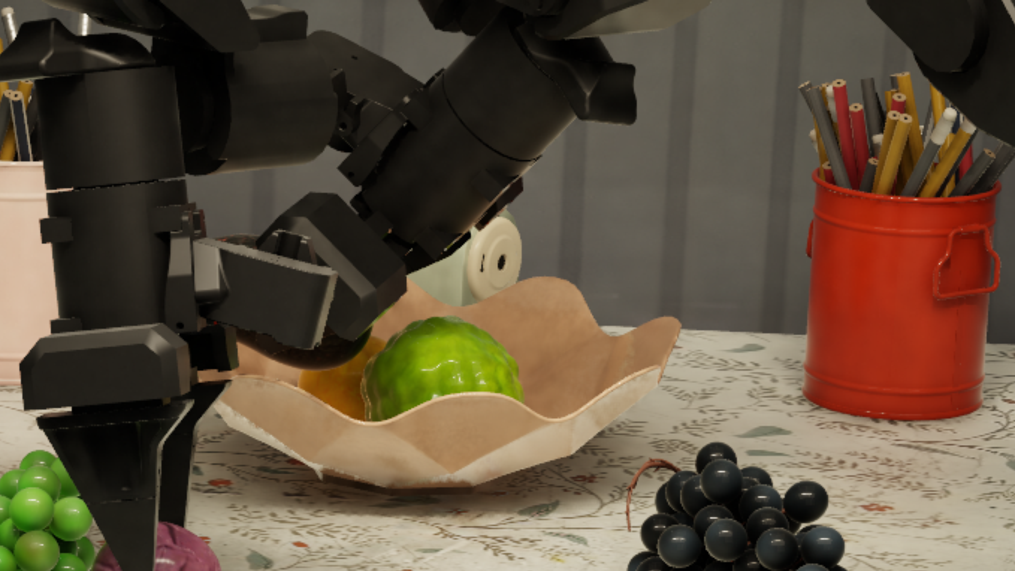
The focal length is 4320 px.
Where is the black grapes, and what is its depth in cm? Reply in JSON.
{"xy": [758, 553], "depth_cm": 179.0}
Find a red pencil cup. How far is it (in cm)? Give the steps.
Location: (878, 322)
Opposite edges: (892, 419), (907, 197)
Size in pixels = sqrt((907 - 892)^2 + (419 - 197)^2) = 223 px
Real size: about 11.4 cm
Distance from the camera = focal length * real size / size in pixels = 4320 * 11.4 / 223 = 220.8 cm
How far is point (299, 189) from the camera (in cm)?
238.0
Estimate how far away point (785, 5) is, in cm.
234.5
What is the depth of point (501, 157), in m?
1.911
